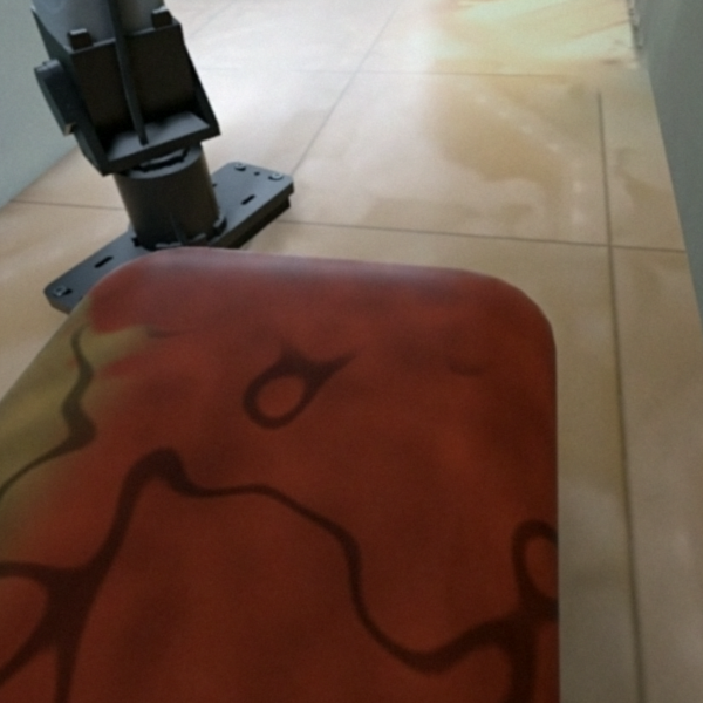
Of the two, the red rounded block near 356,540 and the spot at pixel 247,306, the farther is the spot at pixel 247,306.
Of the spot at pixel 552,565 and the spot at pixel 170,315, the one nearer the lens is the spot at pixel 552,565.
Comparing the spot at pixel 125,686 with the spot at pixel 168,260, the nearer to the camera is the spot at pixel 125,686.
Of the spot at pixel 461,678 and the spot at pixel 226,486, the more remote from the camera is the spot at pixel 226,486.
